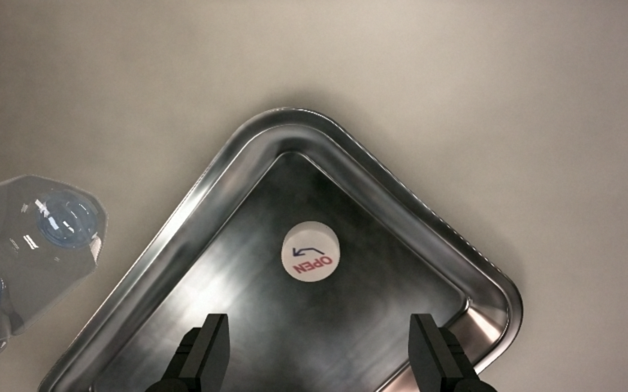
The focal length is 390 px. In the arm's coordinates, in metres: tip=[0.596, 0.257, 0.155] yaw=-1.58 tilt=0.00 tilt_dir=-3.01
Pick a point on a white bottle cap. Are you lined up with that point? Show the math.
White bottle cap: pixel (310, 241)
Where the gripper would land: (317, 266)
Offset right in the image ≈ -0.004 m
Offset up in the image ≈ 0.015 m
Image right, in the arm's axes = (cos(yaw), sin(yaw)) = (cos(-1.58), sin(-1.58)) = (-0.009, -1.000)
Image up, in the arm's axes = (-sin(yaw), cos(yaw)) = (1.000, -0.009)
Move = offset right · image right + offset up · image up = -0.004 · (-0.009, -1.000) + 0.015 · (1.000, -0.009) = (0.015, 0.004) m
Goal = tip + move = (0.596, 0.257) + (0.015, 0.004) = (0.611, 0.261) m
Length of the move = √(0.015² + 0.004²) = 0.016 m
Lined up (within 0.02 m)? 0.016 < 0.02, so yes
